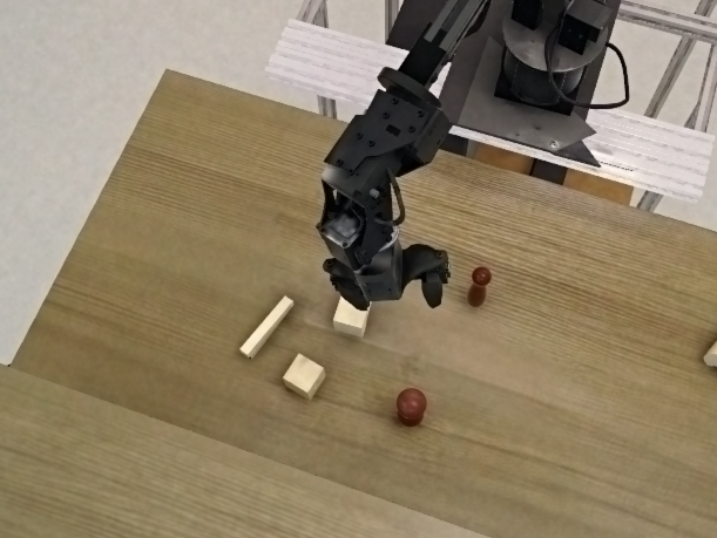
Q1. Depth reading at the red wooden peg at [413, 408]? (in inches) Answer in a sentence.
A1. Judging by eye, the red wooden peg at [413, 408] is 30.9 in from the camera.

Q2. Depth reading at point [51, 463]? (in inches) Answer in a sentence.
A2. Judging by eye, point [51, 463] is 27.5 in from the camera.

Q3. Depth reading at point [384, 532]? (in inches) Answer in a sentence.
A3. Judging by eye, point [384, 532] is 26.5 in from the camera.

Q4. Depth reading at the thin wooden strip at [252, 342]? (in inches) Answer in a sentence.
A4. Judging by eye, the thin wooden strip at [252, 342] is 33.5 in from the camera.

